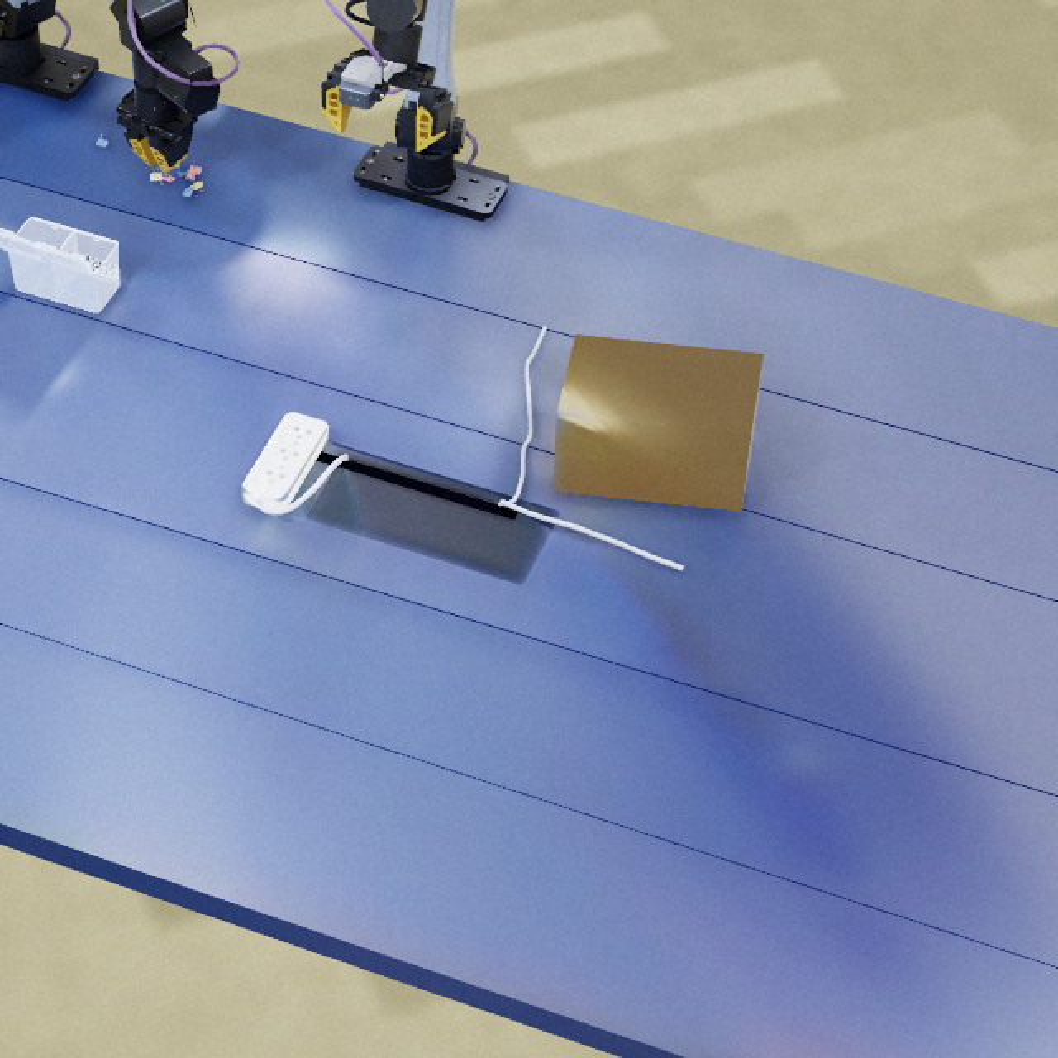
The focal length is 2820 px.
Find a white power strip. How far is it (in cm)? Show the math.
Pixel: (285, 460)
Endpoints: (264, 449), (307, 475)
Size in the image = √((307 - 264)² + (475 - 449)²) = 50 px
Physical size ≈ 6.1 cm
Depth = focal length · physical size / size in the image = 2820 · 6.1 / 50 = 344.0 cm
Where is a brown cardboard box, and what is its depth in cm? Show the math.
Pixel: (619, 402)
Endpoints: (557, 411), (753, 432)
Size in the image = √((753 - 557)² + (432 - 411)²) = 197 px
Physical size ≈ 23.1 cm
Depth = focal length · physical size / size in the image = 2820 · 23.1 / 197 = 330.7 cm
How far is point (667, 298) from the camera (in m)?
3.643
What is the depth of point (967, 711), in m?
3.181
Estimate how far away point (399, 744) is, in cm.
312.2
